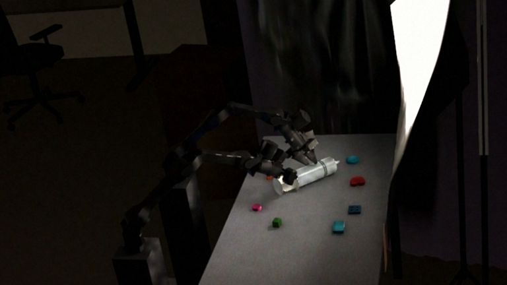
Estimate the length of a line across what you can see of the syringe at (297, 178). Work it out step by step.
True size: about 27.4 cm
Edge pixels: (274, 188), (335, 164)
Size in the image = sqrt((335 - 274)^2 + (188 - 164)^2) = 66 px
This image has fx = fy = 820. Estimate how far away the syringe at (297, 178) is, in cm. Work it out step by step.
Depth = focal length * true size / size in the image = 820 * 27.4 / 66 = 340.4 cm
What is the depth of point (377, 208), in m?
3.095
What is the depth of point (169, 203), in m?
3.500
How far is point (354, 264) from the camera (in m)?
2.813
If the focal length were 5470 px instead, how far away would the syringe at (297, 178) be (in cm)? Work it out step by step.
Depth = focal length * true size / size in the image = 5470 * 27.4 / 66 = 2270.9 cm
